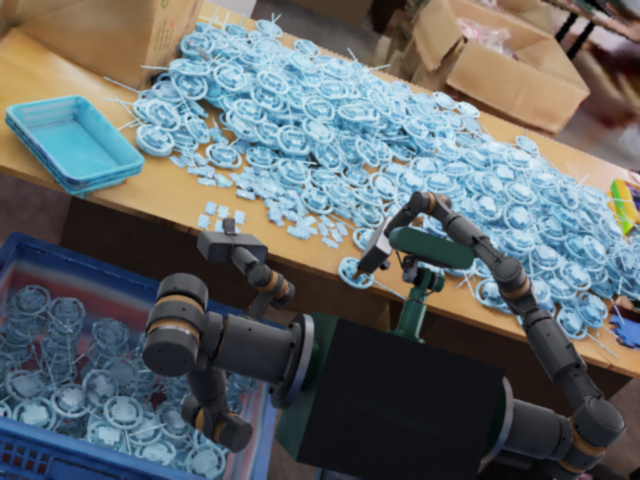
[INFO] the blue wheel housing at pixel [293, 141] ↔ the point at [218, 170] distance: 24 cm
[INFO] the point at [24, 272] distance from lens: 214 cm
[INFO] the point at [163, 367] vs the blue basket at pixel [110, 159] closest: The point at [163, 367]
[INFO] the blue wheel housing at pixel [293, 141] or the point at [215, 321] farther away: The blue wheel housing at pixel [293, 141]
[INFO] the point at [113, 318] camera range: 224 cm
[INFO] the point at [54, 298] depth: 220 cm
[INFO] the point at [218, 170] depth estimate: 208 cm
